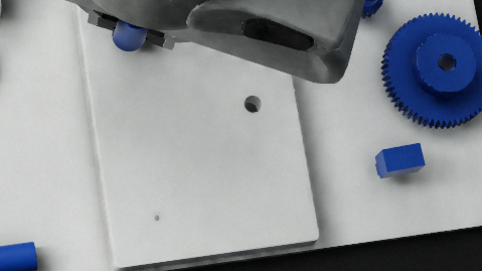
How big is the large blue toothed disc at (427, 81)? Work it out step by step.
Actual size ≈ 6.4 cm
Endpoints: (398, 111), (479, 30)
Size in the image = sqrt((479 - 398)^2 + (111 - 30)^2) = 115 px
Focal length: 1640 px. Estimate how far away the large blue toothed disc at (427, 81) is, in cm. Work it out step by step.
Depth = focal length * actual size / size in the image = 1640 * 6.4 / 115 = 91.3 cm
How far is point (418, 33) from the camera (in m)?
0.88
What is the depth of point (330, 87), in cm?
87.7
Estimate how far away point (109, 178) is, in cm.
82.6
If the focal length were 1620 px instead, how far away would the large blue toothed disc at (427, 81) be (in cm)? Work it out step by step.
Depth = focal length * actual size / size in the image = 1620 * 6.4 / 115 = 90.2 cm
